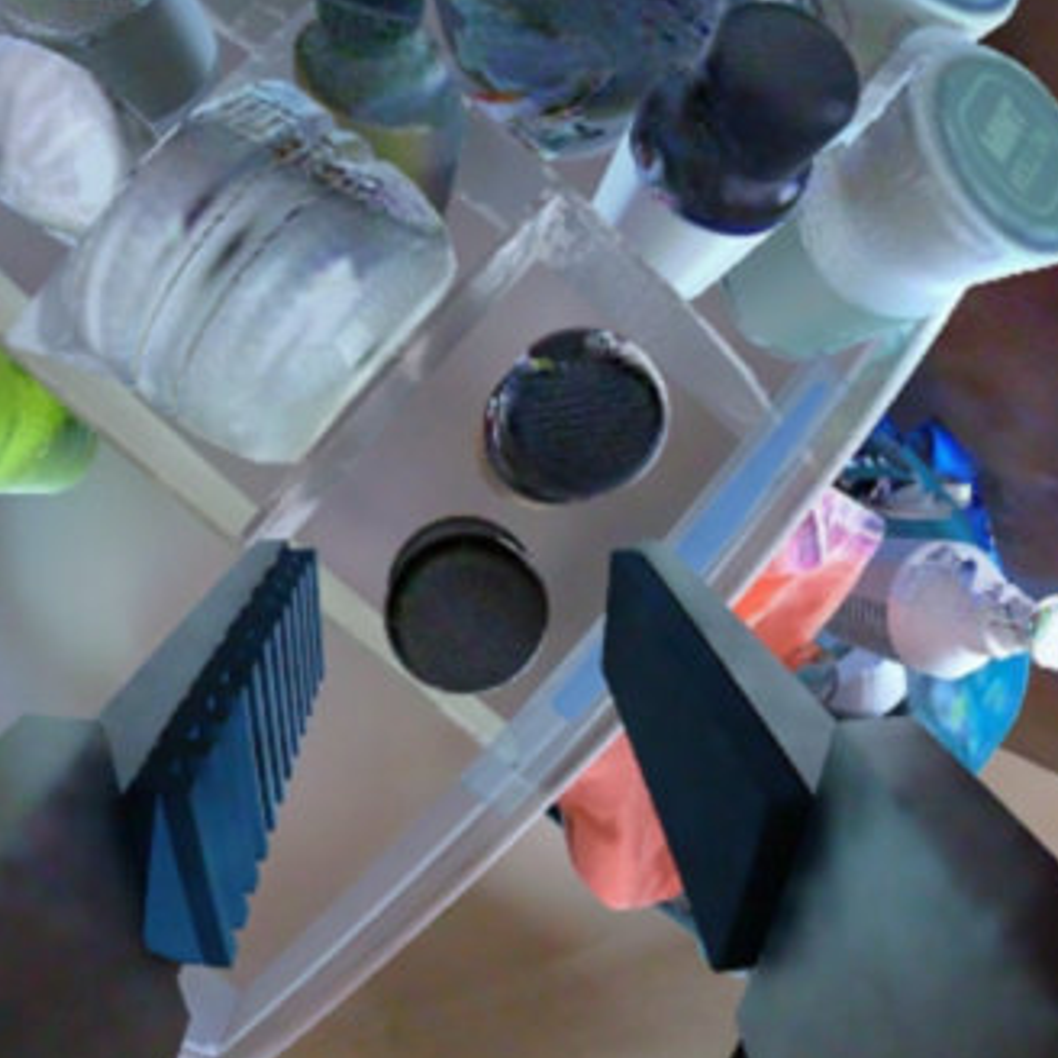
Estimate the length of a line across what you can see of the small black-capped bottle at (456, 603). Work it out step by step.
Physical span ≈ 2.0 cm
Opposite edges: (383, 603), (548, 603)
Apparent span = 548 - 383 = 165 px
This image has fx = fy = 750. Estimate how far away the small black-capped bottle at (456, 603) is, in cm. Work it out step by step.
Depth = focal length · physical span / apparent span = 750 · 2.0 / 165 = 9.1 cm
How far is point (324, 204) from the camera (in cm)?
9.2
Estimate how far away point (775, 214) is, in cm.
9.0
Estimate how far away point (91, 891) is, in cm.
3.4
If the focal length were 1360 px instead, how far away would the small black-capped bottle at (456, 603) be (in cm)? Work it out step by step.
Depth = focal length · physical span / apparent span = 1360 · 2.0 / 165 = 16.5 cm
